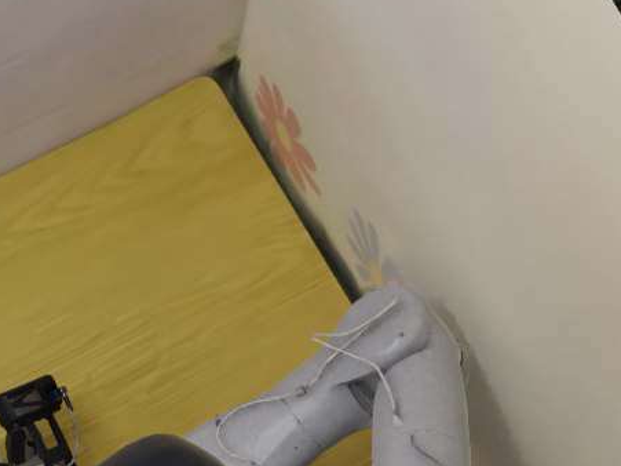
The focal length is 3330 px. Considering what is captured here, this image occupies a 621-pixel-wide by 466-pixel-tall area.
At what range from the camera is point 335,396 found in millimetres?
3223

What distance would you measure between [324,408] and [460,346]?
0.149 m

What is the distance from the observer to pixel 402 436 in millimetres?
3100

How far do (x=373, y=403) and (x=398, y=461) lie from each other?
0.566 ft

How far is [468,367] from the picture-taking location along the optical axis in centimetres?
325.1

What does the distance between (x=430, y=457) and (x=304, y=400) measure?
20.9 cm

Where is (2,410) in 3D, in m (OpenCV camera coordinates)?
(-0.305, 0.175, 3.303)

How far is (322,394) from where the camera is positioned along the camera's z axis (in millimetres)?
3223

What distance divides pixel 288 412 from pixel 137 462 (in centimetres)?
55.2

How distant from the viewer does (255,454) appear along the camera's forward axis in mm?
3227

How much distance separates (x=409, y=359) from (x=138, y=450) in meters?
0.519

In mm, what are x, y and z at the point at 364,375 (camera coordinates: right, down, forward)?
(51, 137, 3197)

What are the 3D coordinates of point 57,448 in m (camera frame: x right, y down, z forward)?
(-0.252, 0.214, 3.315)

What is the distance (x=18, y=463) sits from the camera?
3450mm

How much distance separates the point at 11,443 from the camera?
3445 mm

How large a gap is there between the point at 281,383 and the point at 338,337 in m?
0.076

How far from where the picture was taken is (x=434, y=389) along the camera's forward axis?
10.307ft

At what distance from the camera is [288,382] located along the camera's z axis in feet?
10.652
